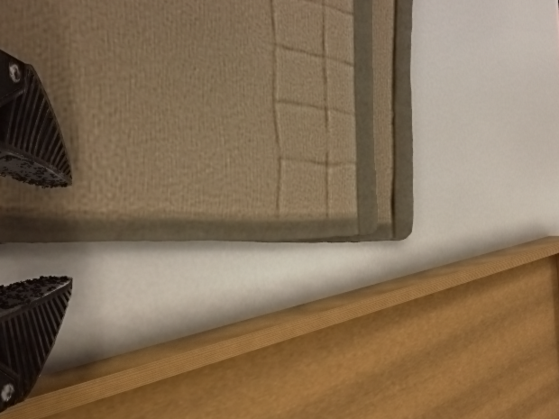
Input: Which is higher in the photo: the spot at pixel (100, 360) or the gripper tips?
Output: The gripper tips.
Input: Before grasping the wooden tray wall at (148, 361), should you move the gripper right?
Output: Yes.
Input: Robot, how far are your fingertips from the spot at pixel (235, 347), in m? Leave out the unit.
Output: 0.089
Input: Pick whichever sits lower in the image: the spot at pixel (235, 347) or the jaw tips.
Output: The spot at pixel (235, 347).
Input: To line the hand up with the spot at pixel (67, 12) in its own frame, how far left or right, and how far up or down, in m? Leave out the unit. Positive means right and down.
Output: -0.003, -0.088
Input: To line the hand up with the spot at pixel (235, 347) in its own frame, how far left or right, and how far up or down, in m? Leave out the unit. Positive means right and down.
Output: 0.060, 0.051
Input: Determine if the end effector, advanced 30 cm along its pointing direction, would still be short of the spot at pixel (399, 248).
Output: No.
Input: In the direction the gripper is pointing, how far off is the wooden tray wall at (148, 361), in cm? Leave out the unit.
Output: 1.9
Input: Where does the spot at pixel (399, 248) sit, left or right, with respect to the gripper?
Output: right
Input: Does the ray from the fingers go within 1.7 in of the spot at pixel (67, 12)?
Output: No.
